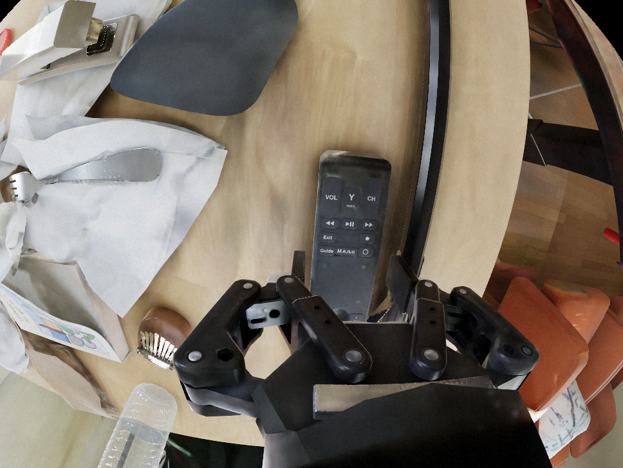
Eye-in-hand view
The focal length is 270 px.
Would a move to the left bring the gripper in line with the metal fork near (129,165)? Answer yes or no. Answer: Yes
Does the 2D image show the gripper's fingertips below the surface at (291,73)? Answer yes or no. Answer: Yes
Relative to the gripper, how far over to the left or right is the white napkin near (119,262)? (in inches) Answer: Left by 6.9 inches
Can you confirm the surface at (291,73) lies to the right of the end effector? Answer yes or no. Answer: No
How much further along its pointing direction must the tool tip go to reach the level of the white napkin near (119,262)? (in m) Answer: Roughly 0.005 metres
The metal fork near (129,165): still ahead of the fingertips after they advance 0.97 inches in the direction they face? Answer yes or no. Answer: No
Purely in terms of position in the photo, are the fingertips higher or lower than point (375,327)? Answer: Higher
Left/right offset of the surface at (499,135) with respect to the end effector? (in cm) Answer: Right by 12.1 centimetres
